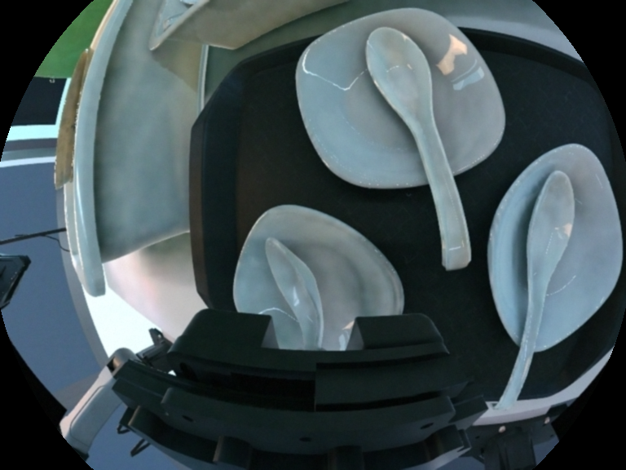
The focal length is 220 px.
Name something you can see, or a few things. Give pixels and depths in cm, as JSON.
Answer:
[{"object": "white spoon", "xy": [409, 88], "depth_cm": 11.6}, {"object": "beige bowl", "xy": [68, 176], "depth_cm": 16.7}]

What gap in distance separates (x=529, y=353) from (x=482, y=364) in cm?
5.9

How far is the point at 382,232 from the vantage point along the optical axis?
15.1cm

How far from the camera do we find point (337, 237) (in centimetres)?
14.4

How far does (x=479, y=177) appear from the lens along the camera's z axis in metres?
0.116

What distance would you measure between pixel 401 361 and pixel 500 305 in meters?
0.114

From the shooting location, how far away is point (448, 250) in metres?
0.091

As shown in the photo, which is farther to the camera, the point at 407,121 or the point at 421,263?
the point at 421,263

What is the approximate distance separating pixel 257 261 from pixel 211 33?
8.99 inches

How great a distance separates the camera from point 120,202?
12.5cm

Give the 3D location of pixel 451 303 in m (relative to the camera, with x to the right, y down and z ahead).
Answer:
(0.102, 0.051, 0.136)

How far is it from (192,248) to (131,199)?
79 mm

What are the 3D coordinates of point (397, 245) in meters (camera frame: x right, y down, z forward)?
(0.059, 0.007, 0.148)

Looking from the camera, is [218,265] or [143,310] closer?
[218,265]

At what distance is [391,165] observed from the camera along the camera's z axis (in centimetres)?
12.3

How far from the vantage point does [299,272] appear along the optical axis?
0.131 m

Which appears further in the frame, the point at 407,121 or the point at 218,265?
the point at 218,265

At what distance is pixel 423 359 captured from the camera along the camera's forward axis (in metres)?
0.035
